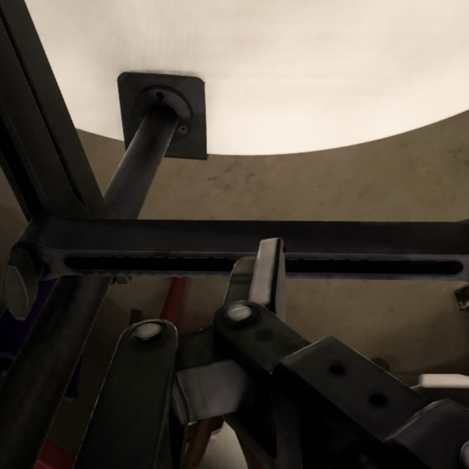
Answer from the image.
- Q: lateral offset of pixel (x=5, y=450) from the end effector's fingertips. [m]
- Left by 0.153 m.
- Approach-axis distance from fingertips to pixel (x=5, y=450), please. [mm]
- 6 mm.
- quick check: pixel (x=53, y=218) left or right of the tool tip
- Left.
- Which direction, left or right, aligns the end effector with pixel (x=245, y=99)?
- Left.
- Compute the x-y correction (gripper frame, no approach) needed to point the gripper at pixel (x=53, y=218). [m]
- Left by 0.163 m, then down by 0.033 m.
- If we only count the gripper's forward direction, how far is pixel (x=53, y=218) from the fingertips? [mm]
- 91 mm.
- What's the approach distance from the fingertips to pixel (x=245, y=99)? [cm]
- 31.8 cm.
